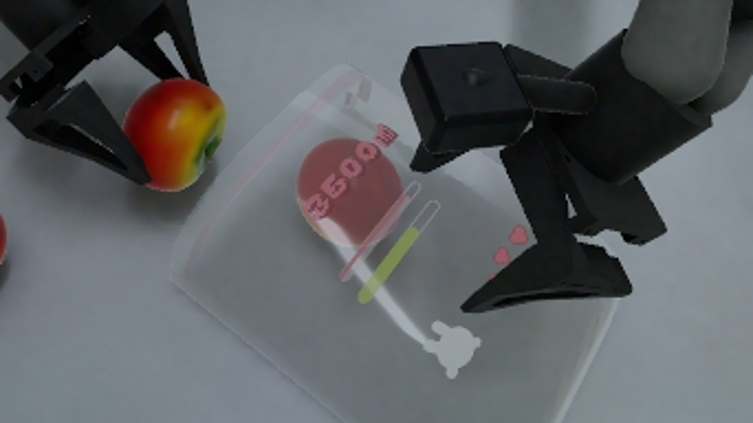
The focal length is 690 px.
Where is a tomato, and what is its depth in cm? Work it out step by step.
Position in the image: (186, 111)
Edge pixels: (158, 83), (199, 175)
Size in the image = √((199 − 158)² + (175 − 83)²) = 101 px
Real size ≈ 6.2 cm
Distance = focal length × real size ÷ size in the image = 690 × 6.2 ÷ 101 = 42.4 cm
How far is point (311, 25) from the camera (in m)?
0.594
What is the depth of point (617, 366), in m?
0.459
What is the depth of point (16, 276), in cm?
43.4
